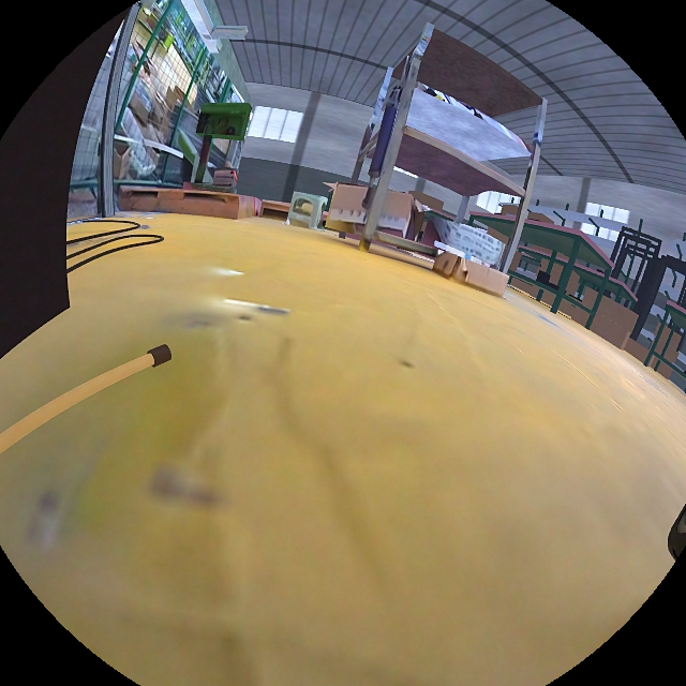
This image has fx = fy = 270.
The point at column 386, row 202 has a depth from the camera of one hundred twenty-three centimetres.
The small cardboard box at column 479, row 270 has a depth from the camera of one hundred ten centimetres.
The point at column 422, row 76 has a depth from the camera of one hundred fifteen centimetres.
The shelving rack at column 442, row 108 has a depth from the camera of one hundred one centimetres.
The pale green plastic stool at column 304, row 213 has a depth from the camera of one hundred ninety-three centimetres.
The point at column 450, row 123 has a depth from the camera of one hundred fifteen centimetres.
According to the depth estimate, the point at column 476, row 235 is one hundred twenty-seven centimetres from the camera.
